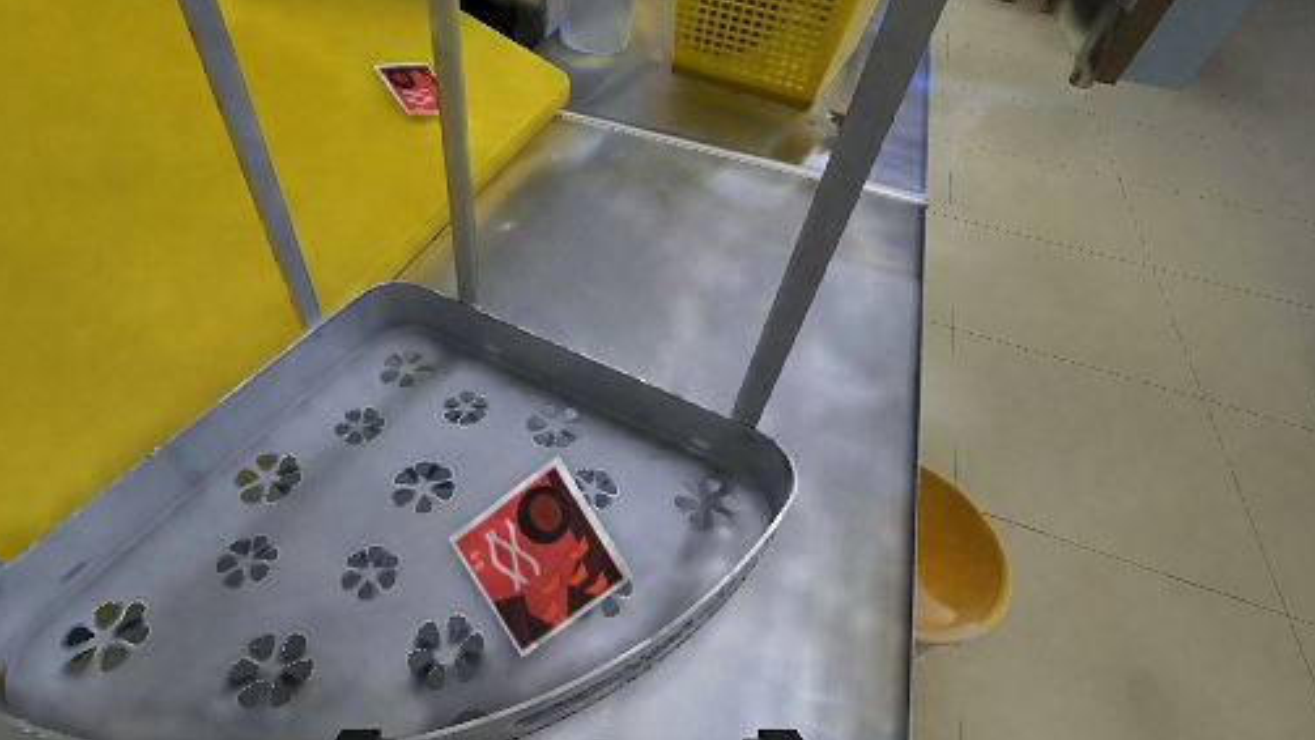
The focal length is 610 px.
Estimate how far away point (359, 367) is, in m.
0.319
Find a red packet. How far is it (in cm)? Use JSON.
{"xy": [550, 584], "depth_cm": 24.1}
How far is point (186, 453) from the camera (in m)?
0.254
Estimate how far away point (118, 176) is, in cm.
35.8
